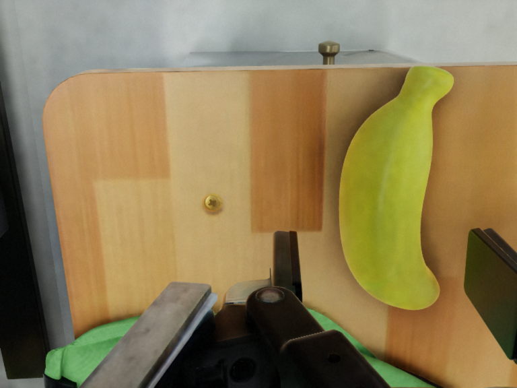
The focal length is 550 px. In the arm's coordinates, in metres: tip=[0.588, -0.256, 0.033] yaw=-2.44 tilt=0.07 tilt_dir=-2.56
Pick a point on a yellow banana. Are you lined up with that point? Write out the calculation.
Yellow banana: at (390, 218)
Going straight down, the gripper lands at: (360, 218)
Error right in the picture ≈ 0.008 m
Error up in the picture ≈ 0.002 m
Picture right, in the arm's axes = (cos(yaw), sin(yaw)) = (cos(-2.44), sin(-2.44)) = (-0.764, -0.645)
Picture up, in the arm's axes = (-sin(yaw), cos(yaw)) = (0.645, -0.764)
Move = error right * picture right + error up * picture up = 0.008 * (-0.764, -0.645) + 0.002 * (0.645, -0.764) = (-0.005, -0.007) m
New position = tip + move = (0.588, -0.256) + (-0.005, -0.007) = (0.583, -0.263) m
Distance to move = sqrt((-0.005)^2 + (-0.007)^2) = 0.009 m
Lined up (within 0.02 m)? 0.009 < 0.02, so yes
